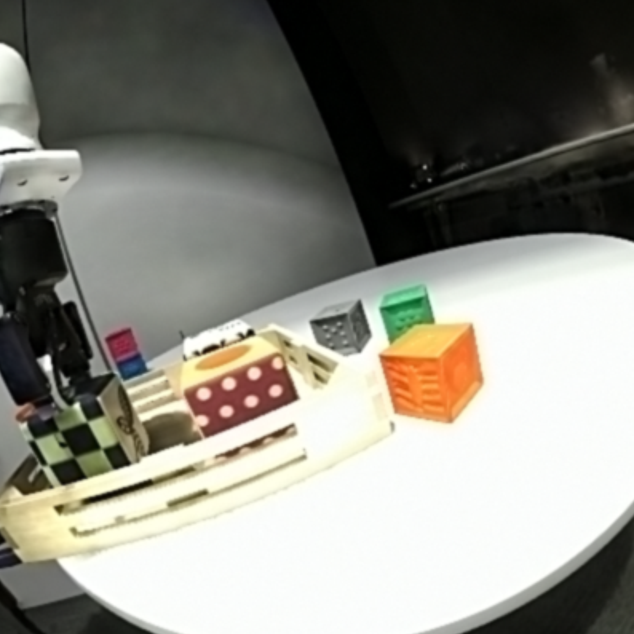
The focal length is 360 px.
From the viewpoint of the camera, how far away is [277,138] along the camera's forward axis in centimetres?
115.2

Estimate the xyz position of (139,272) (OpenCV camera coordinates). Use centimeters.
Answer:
(-51.1, -12.5, 94.2)

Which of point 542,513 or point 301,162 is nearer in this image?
point 542,513

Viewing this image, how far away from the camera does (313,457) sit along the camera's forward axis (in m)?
0.227

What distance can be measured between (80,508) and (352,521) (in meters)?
0.175

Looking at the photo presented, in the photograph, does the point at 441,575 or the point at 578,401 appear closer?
the point at 441,575

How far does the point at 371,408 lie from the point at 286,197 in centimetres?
105.8

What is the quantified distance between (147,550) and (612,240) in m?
0.693

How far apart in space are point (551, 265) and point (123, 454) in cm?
57.0

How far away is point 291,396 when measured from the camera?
0.260 meters

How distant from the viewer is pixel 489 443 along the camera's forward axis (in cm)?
19.7

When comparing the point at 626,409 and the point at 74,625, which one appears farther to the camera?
the point at 74,625

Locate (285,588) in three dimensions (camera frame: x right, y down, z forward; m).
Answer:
(-0.011, 0.133, 0.140)

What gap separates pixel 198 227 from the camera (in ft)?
3.371

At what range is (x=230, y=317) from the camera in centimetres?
108.8

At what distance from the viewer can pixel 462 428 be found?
0.222m

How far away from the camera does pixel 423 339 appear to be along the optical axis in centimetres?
26.1
